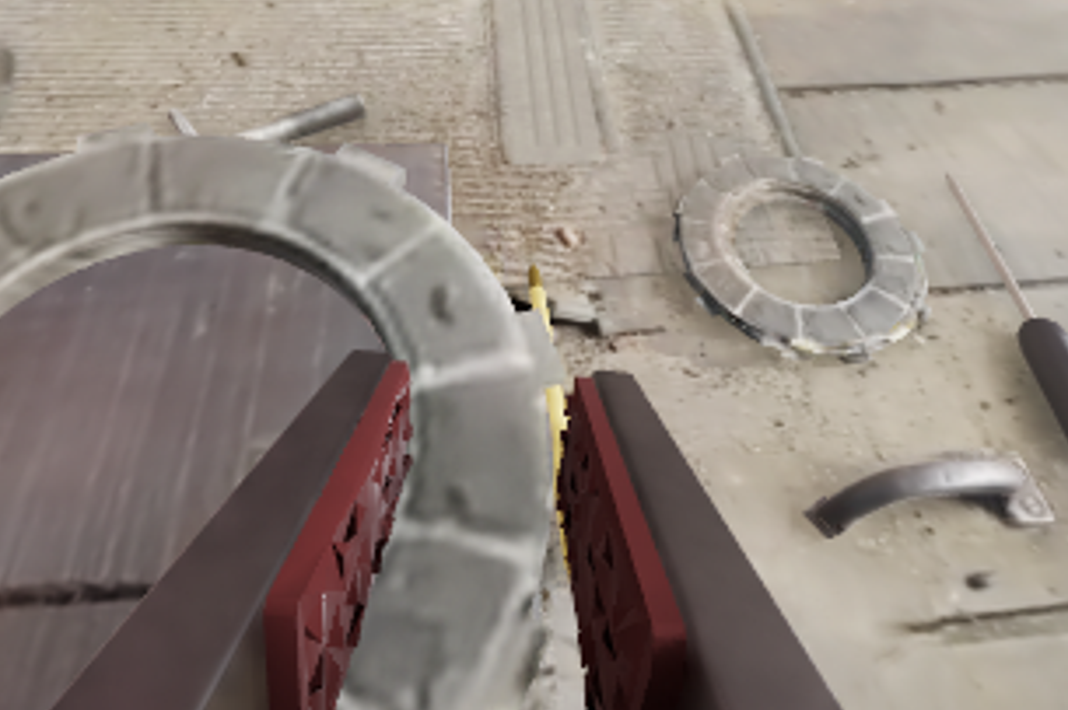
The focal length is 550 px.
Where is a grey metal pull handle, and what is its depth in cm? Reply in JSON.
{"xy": [884, 491], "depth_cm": 18.7}
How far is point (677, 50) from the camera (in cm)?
32.4
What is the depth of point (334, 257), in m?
0.085
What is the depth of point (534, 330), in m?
0.081
